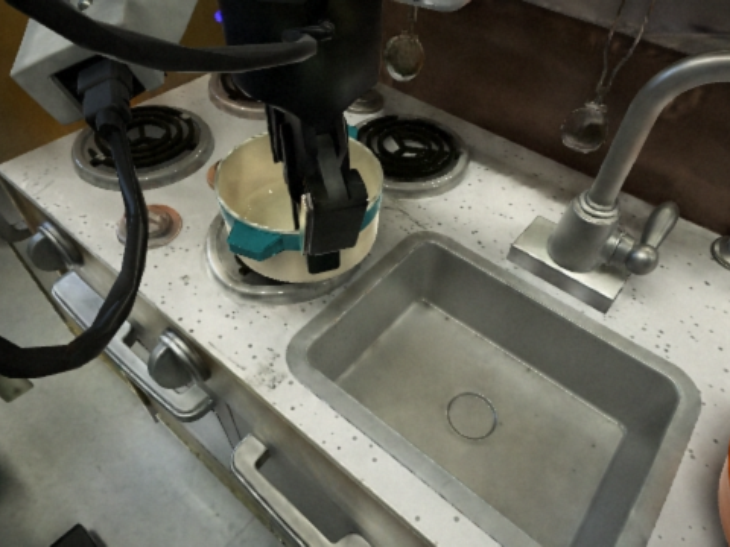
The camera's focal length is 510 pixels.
Query: What's the distance from my viewpoint to the tap spout at (668, 82)?
Result: roughly 0.294 metres
Query: Is the gap between the camera and the sink at (557, 453) smaller than 0.27 metres? True or false?
Result: false
Query: how far away is the oven knob at (172, 376) from the camera in this shot
Result: roughly 0.412 metres
Query: How far does the spot at pixel (444, 111) lie from the point of view of this shot?
Result: roughly 0.585 metres
Query: Under 1 metre from the camera, the hanging strainer utensil at (403, 43)? True or false?
Result: true
Query: Estimate the camera's range to the faucet at (592, 242).
Result: roughly 0.375 metres
Query: Is the tap lever at (636, 265) located more distant from the camera compared to the spot at pixel (586, 23)? True or false?
Result: false
Query: What distance is the spot at pixel (90, 91) from the camera at?
Result: roughly 0.151 metres
